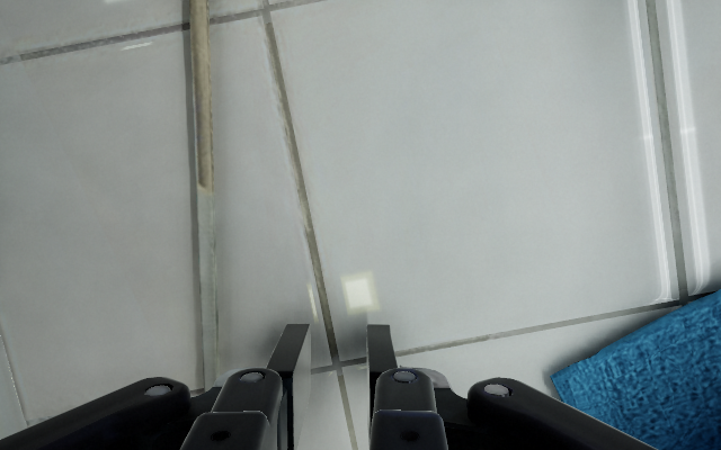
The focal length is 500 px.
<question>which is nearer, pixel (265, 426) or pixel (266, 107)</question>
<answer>pixel (265, 426)</answer>
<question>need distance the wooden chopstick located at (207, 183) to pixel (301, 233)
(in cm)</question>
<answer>3.1</answer>
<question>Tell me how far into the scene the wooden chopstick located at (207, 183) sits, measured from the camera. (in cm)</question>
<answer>14.8</answer>
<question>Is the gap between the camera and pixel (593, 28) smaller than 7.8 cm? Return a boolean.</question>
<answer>False</answer>
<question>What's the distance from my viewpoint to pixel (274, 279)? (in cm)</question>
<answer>15.6</answer>
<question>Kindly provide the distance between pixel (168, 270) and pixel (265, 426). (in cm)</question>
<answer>8.8</answer>
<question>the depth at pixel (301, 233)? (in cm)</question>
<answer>15.4</answer>
